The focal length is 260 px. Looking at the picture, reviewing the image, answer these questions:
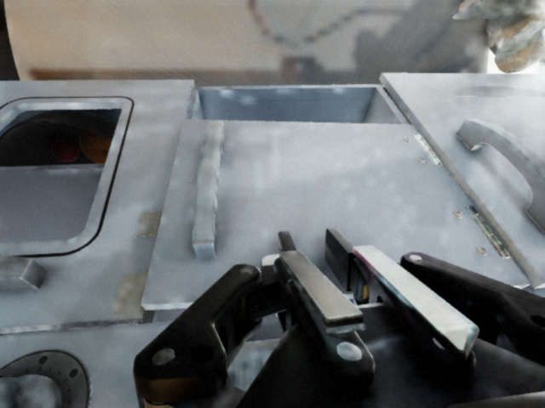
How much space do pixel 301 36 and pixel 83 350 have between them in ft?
1.345

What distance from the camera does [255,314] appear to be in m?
0.110

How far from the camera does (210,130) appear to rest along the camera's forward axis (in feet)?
0.684

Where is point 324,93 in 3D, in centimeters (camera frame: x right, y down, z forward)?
(7.1, -14.9, 35.8)

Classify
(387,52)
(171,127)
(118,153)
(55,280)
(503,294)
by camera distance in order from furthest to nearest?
(387,52), (171,127), (118,153), (55,280), (503,294)

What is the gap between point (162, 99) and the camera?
0.304 metres

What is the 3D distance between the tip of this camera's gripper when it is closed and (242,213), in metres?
0.052

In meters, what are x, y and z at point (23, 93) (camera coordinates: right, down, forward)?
(-0.283, -0.125, 0.301)

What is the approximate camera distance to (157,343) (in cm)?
7.3

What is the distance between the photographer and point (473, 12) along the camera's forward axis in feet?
1.124

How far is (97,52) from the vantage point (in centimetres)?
36.1

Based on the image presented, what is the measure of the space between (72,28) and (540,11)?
57.7 centimetres

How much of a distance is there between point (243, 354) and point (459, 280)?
0.107 m

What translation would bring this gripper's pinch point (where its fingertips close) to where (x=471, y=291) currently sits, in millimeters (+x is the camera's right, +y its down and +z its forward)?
(51, 7, -69)

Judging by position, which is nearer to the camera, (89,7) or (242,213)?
(242,213)

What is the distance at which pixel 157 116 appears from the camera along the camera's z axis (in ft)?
0.921

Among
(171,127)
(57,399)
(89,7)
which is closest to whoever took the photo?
(57,399)

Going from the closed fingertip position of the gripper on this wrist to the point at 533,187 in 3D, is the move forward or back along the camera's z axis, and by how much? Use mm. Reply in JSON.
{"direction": "forward", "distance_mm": 30}

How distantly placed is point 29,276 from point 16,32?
369 millimetres

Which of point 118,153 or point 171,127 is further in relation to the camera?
point 171,127

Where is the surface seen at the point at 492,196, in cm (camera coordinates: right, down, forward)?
(17.6, -0.6, 21.2)

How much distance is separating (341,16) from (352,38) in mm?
35

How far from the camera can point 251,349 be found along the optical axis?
14.0 cm

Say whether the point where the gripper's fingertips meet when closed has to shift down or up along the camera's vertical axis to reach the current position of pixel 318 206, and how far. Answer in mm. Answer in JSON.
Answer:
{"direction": "up", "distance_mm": 23}

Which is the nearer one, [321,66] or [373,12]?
[373,12]

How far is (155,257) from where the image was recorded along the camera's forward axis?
161 millimetres

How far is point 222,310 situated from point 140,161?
193 mm
